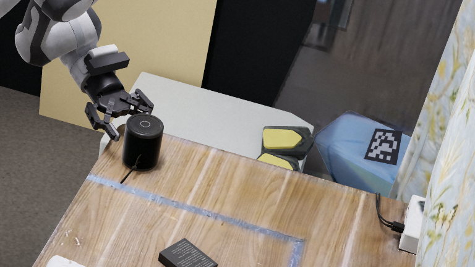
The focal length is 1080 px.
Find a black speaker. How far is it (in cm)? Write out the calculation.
Position in the image: (143, 145)
Opposite edges: (138, 171), (146, 113)
Size in pixels = √((146 - 138)² + (171 - 113)²) = 59 px
Physical size ≈ 12.4 cm
Distance = focal length · physical size / size in pixels = 1080 · 12.4 / 59 = 227.0 cm
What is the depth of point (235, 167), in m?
2.348
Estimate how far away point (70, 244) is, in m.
2.068
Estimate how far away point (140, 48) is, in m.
3.584
